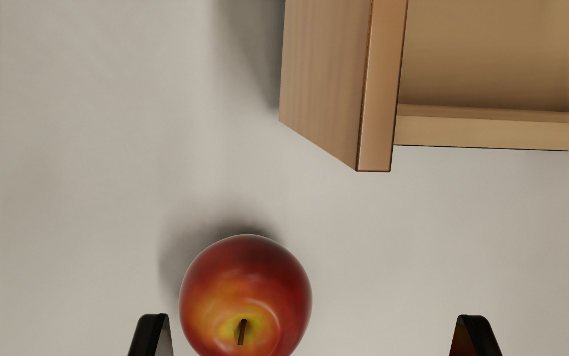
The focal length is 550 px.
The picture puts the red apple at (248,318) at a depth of 319 millimeters.
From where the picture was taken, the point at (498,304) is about 427 millimeters away.
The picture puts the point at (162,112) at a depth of 349 millimeters.
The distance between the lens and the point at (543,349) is 444 millimeters.
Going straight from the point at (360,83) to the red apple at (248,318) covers 174 millimeters.
